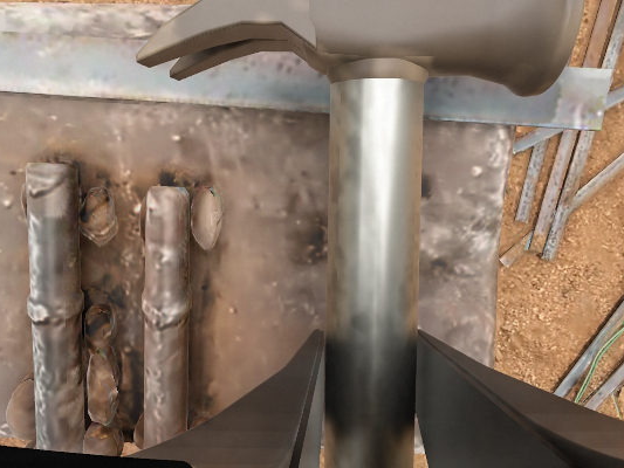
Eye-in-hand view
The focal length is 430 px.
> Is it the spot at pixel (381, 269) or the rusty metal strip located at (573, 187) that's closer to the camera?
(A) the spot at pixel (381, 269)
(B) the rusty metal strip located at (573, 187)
(A)
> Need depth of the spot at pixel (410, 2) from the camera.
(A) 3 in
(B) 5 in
(A)
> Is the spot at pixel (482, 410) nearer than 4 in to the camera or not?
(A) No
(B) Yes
(B)
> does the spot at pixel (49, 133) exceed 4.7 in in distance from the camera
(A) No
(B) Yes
(B)
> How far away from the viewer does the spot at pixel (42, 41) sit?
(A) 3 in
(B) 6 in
(B)
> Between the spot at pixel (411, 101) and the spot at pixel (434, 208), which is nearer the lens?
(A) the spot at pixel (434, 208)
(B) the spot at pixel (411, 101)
(B)
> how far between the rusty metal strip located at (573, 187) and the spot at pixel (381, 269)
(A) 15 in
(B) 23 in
(B)
